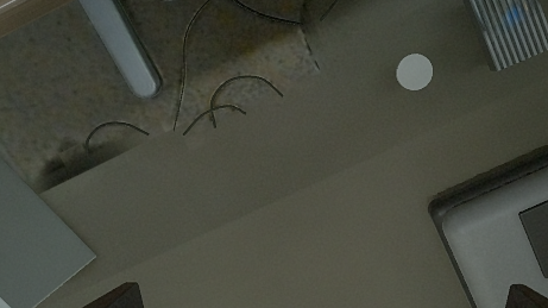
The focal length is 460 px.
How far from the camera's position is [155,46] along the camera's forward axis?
3.519 ft

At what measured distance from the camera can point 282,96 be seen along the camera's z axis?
41.51 inches

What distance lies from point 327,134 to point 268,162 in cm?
15.3

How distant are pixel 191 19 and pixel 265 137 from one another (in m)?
0.305

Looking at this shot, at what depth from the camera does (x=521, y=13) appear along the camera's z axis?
0.651m

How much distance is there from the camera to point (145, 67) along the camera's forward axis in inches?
41.39

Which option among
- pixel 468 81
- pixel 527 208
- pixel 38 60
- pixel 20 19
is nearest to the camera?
pixel 20 19

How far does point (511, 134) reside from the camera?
3.337 ft

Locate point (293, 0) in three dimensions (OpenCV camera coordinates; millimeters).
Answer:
(43, -334, 1021)

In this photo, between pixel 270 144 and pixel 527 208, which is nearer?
pixel 527 208

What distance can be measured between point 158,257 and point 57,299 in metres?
0.289

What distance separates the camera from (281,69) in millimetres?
1050

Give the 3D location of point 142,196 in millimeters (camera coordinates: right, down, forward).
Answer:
(-313, 103, 1141)

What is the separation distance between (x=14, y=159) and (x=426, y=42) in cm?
99.3

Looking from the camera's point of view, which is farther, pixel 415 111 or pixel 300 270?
pixel 300 270

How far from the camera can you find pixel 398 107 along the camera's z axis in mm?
1035

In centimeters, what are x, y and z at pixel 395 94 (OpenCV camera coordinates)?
(27.4, -13.4, 103.1)

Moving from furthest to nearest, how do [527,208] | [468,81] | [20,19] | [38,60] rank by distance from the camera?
[38,60]
[468,81]
[527,208]
[20,19]

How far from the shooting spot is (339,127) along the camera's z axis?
3.473 ft

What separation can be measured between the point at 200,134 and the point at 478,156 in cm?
64.6

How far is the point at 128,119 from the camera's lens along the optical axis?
43.69 inches

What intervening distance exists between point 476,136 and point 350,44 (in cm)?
35.6
